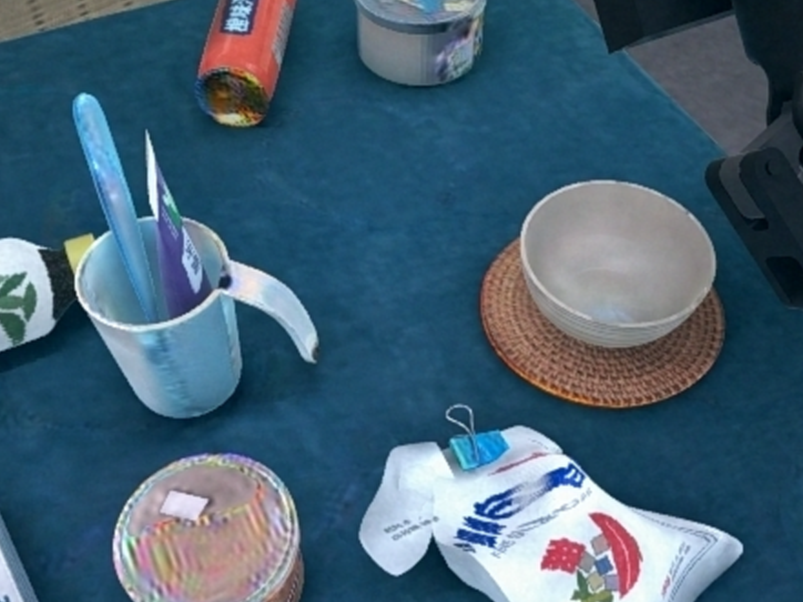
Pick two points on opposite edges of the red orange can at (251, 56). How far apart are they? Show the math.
Real size ≈ 5.5 cm
Opposite edges: (206, 45), (280, 63)
Apparent size = sqrt((280 - 206)^2 + (63 - 45)^2) = 76 px
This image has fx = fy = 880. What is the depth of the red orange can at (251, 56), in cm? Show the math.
Distance = focal length * real size / apparent size = 880 * 5.5 / 76 = 63.7 cm
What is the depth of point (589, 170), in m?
0.662
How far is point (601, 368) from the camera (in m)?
0.548
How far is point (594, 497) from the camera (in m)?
0.440
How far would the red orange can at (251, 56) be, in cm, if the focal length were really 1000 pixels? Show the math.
Distance = focal length * real size / apparent size = 1000 * 5.5 / 76 = 72.4 cm
